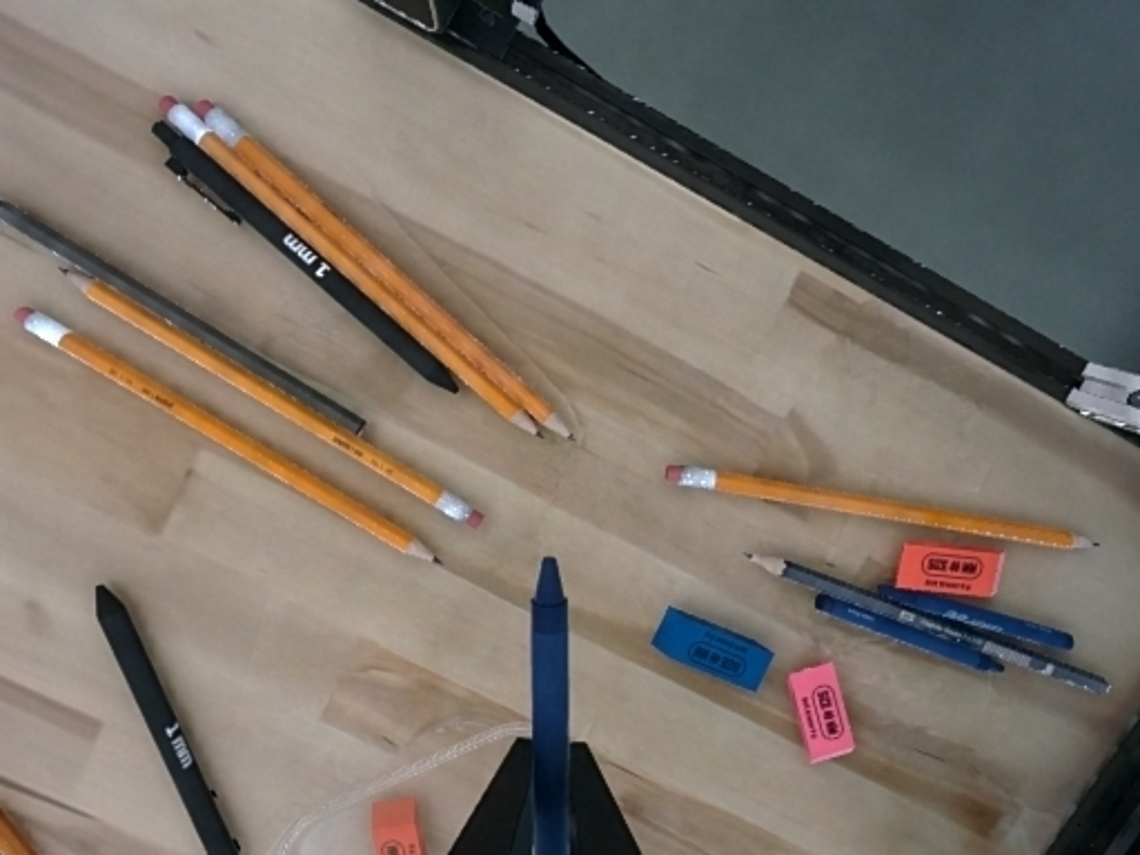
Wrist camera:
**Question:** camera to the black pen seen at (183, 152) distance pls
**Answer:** 212 millimeters

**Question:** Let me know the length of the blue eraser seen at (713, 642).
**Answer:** 49 millimeters

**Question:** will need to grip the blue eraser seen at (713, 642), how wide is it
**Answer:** 21 millimeters

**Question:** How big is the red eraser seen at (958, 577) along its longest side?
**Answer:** 43 millimeters

